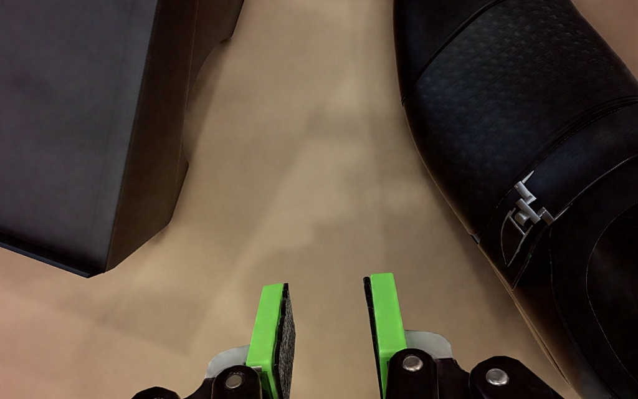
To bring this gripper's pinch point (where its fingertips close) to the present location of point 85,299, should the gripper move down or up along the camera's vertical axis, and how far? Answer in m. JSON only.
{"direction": "down", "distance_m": 0.024}

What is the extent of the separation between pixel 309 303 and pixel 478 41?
167 mm

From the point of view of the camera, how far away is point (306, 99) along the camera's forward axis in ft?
0.881

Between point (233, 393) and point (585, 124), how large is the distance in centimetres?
16.1

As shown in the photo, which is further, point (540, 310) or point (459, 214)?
point (459, 214)

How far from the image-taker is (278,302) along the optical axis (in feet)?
0.478

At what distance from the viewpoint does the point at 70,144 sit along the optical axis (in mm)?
197

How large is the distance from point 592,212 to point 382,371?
0.105m

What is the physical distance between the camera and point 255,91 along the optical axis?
0.269 m

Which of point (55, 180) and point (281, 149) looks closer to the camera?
point (55, 180)

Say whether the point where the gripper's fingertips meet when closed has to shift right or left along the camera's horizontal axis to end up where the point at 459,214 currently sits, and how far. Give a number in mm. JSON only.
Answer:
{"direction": "right", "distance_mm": 68}

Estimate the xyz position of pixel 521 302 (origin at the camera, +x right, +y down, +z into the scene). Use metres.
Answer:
(0.096, 0.049, 0.223)

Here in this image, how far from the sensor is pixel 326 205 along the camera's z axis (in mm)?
271

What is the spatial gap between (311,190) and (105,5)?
0.454ft

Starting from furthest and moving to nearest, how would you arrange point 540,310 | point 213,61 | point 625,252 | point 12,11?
1. point 213,61
2. point 625,252
3. point 540,310
4. point 12,11

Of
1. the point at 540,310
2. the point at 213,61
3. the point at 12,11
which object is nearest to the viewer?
the point at 12,11

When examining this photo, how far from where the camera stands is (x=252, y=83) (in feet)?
0.883

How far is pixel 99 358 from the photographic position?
28.2 centimetres

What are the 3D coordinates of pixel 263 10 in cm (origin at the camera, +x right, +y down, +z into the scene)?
(-3.2, -10.7, 26.7)

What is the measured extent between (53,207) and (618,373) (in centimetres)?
24.4

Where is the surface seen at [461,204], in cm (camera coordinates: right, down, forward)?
(7.1, 0.3, 23.3)

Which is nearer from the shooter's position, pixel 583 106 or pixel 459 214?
pixel 583 106

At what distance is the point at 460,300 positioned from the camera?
271 millimetres

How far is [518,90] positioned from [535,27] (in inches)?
1.29

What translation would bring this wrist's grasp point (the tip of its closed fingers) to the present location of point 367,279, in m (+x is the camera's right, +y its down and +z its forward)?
(0.012, -0.010, -0.009)

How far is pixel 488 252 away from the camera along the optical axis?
219 millimetres

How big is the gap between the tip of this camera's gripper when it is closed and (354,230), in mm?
114
